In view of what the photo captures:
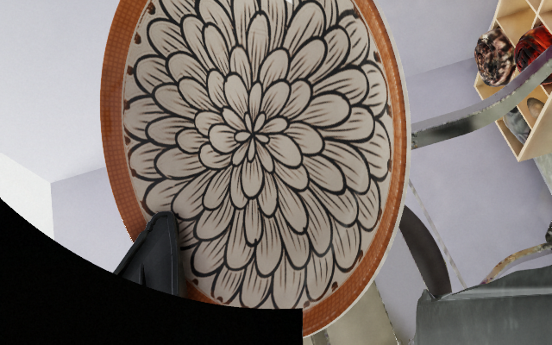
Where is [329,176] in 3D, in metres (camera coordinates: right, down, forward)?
(0.026, 0.002, 0.233)

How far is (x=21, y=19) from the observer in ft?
1.96

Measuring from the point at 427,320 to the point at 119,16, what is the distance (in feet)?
0.80

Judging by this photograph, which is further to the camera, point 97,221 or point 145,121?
point 97,221

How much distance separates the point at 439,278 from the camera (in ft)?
1.08

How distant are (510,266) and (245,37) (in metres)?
0.58

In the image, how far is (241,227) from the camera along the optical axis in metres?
0.28

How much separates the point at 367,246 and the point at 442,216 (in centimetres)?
71.3

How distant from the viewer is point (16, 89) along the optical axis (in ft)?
2.32

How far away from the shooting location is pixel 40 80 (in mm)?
705

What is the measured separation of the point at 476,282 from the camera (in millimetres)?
817

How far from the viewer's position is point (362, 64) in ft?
0.67

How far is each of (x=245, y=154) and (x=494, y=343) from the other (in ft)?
0.66

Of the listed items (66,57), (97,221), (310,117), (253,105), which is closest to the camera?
(310,117)

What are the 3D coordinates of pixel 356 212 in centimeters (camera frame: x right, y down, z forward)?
(3.6, 1.8, 21.9)

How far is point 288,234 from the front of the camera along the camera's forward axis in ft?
0.84

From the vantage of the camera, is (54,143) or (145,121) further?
(54,143)
